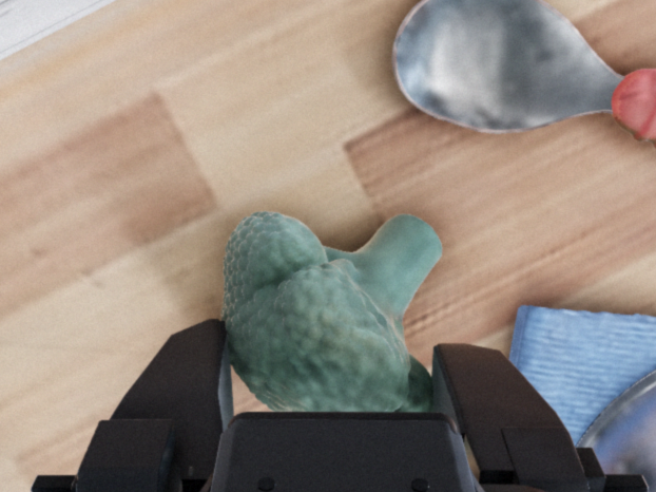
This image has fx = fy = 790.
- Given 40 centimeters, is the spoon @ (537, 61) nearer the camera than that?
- Yes
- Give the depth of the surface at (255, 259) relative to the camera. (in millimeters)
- Roughly 152 millimeters
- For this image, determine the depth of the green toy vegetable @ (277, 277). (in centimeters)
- Roughly 15.1 centimeters
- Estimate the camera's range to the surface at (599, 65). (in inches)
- Roughly 6.9 inches
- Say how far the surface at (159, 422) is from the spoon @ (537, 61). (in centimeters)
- Roughly 11.3 centimeters
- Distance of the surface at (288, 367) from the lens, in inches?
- Roughly 5.8 inches
